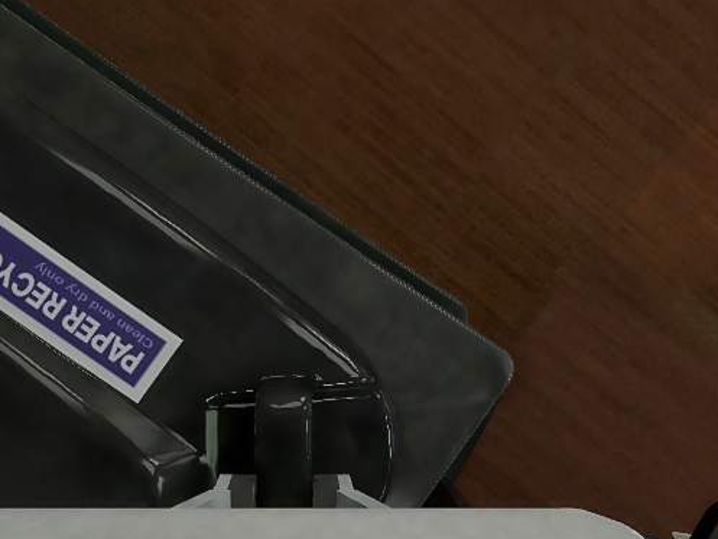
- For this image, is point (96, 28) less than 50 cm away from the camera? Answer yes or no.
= No.
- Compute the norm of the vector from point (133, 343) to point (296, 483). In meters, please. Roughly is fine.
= 0.09
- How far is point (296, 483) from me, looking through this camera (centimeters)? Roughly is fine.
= 18
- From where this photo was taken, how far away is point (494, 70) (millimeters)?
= 1309
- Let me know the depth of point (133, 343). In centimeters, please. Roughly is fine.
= 19
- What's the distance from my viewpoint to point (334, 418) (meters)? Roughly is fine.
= 0.21
